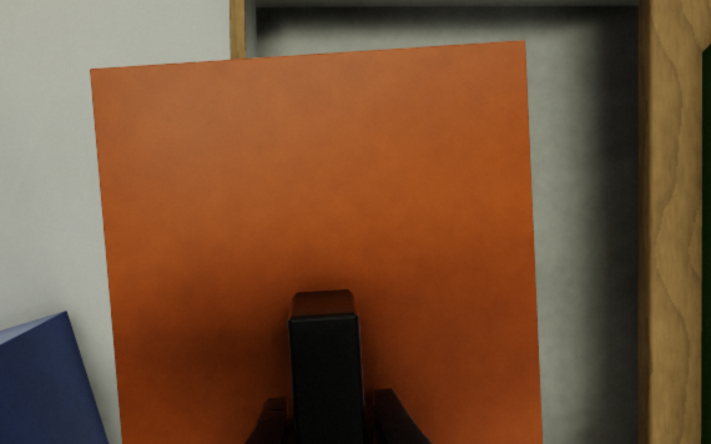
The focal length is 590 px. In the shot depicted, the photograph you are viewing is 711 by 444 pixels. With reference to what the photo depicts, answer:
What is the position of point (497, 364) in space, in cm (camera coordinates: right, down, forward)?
(2.8, 2.8, 12.0)

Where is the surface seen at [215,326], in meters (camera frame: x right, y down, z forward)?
(-0.028, 0.021, 0.116)

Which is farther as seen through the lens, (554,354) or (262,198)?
(554,354)

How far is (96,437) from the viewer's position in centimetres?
23.5

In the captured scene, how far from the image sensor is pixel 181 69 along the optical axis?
11.1 cm

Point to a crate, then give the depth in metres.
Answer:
[23, 413], 0.188 metres

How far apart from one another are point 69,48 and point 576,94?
0.646ft

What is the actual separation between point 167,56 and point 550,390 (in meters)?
0.194

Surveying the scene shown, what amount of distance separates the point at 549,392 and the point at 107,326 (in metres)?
0.173

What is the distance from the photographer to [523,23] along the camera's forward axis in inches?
7.85

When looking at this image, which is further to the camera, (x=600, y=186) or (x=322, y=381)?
(x=600, y=186)

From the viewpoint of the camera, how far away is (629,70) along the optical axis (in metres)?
0.204

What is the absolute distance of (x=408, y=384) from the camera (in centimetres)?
11.9

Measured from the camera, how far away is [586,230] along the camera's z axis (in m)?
0.205

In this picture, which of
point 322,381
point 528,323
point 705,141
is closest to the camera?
point 322,381

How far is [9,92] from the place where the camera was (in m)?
0.233

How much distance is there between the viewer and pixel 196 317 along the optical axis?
0.378ft
